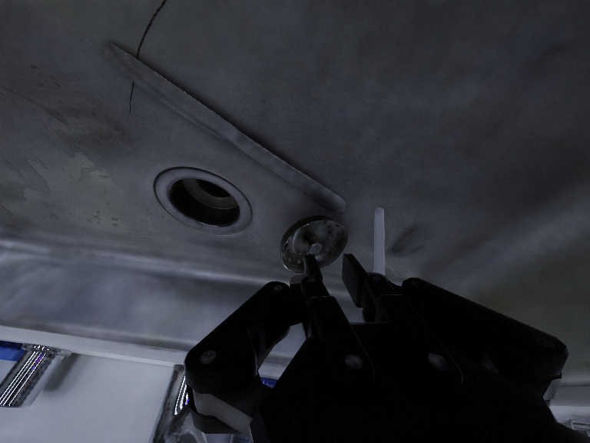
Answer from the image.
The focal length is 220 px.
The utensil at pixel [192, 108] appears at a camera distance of 0.167 m.
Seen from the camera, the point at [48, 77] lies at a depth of 0.162 m.
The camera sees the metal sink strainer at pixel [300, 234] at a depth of 0.250 m.
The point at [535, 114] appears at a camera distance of 0.142 m.
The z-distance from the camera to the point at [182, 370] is 0.296 m.
